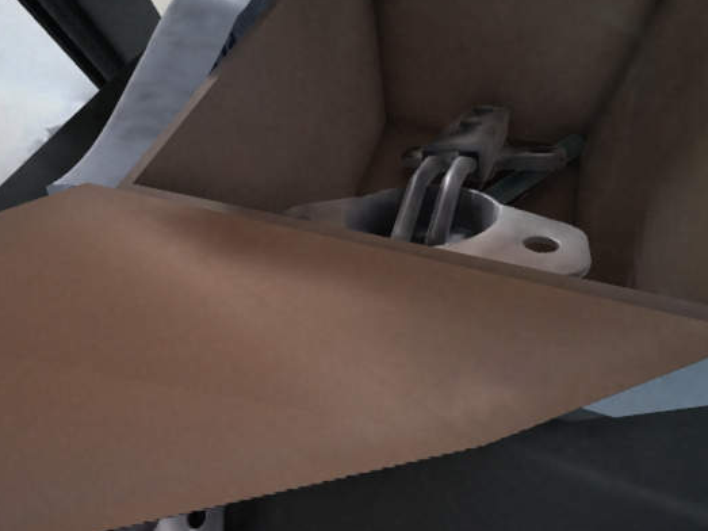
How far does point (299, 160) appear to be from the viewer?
98 millimetres

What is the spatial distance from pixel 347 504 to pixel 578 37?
0.535 feet

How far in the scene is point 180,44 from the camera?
0.067 m

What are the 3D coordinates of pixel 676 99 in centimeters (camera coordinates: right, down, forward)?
(7.4, -3.8, 7.0)

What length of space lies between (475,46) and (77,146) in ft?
0.697

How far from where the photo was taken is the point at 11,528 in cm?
3.0

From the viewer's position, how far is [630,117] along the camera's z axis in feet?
0.305

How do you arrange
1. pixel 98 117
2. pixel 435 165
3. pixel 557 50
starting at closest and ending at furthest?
pixel 435 165 → pixel 557 50 → pixel 98 117

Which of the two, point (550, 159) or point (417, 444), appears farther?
point (550, 159)

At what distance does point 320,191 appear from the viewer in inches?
4.50

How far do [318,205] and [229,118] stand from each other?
2.5 cm

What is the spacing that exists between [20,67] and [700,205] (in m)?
1.884

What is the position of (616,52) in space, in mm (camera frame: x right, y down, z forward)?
(87, -71, 103)

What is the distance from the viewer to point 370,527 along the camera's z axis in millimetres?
94

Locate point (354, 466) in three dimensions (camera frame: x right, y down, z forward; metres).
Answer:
(0.000, 0.016, 0.028)

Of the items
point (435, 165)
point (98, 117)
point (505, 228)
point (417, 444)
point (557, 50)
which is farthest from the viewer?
point (98, 117)

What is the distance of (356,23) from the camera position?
0.111 meters

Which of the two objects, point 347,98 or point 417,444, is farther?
point 347,98

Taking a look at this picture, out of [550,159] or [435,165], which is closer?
[435,165]

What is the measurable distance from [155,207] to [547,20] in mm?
128

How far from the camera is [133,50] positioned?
519 millimetres

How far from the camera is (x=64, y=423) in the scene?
3.4 centimetres
